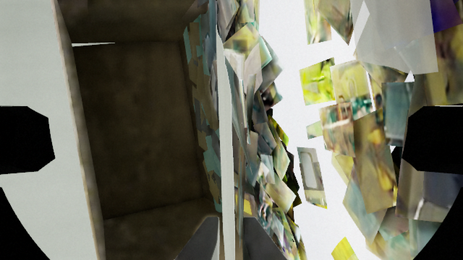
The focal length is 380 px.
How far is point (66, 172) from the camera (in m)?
0.74
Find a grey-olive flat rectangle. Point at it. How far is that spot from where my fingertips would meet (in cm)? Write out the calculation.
Where the fingertips would meet: pixel (230, 230), depth ≈ 12.5 cm
Grey-olive flat rectangle: pixel (307, 168), depth ≈ 27.5 cm
Forward = object depth - fingertip depth = 27.5 - 12.5 = 15.0 cm
Right of the fingertips ≈ 5.5 cm
Down from the fingertips ≈ -0.5 cm
Distance = sqrt(forward^2 + right^2 + down^2) = sqrt(15.0^2 + 5.5^2 + (-0.5)^2) = 16.0 cm
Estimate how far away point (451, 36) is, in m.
0.13
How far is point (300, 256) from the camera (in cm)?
30.5
